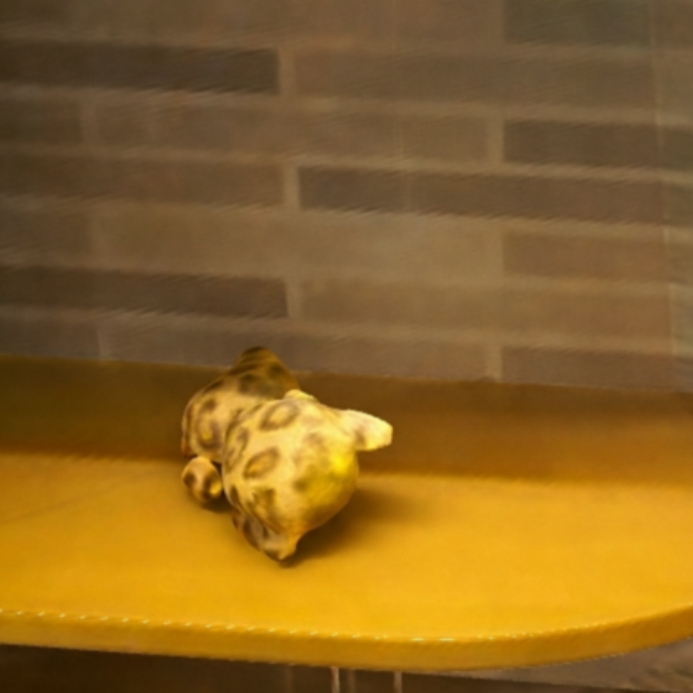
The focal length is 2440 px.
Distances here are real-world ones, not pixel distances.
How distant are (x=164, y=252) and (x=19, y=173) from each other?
0.148 ft

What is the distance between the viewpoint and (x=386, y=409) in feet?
2.17

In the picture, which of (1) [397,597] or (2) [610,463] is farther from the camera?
(2) [610,463]

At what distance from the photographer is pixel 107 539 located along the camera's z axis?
23.70 inches

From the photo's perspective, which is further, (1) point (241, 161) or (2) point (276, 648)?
(1) point (241, 161)

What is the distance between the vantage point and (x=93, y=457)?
2.102 feet

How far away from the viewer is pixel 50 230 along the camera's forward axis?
2.228 feet

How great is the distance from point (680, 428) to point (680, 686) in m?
0.10

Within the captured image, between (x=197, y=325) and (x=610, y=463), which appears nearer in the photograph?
(x=610, y=463)

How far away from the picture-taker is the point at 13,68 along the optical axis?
65.9 centimetres

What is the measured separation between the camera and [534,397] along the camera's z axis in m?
0.67

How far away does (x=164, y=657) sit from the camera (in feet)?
2.51

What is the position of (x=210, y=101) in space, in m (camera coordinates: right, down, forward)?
(-0.036, -0.065, 0.654)

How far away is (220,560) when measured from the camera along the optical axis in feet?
1.94

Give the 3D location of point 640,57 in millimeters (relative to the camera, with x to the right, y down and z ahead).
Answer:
(76, -74, 627)

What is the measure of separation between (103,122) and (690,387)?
176 mm

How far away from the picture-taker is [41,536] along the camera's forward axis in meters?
0.60

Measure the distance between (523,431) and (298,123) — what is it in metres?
0.10

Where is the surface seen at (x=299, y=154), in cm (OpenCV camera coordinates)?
(-1.3, -5.2, 65.6)

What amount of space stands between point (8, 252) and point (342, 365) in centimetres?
9.9

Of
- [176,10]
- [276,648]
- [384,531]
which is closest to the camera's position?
[276,648]

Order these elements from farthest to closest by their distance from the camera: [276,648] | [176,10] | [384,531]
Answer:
[176,10], [384,531], [276,648]
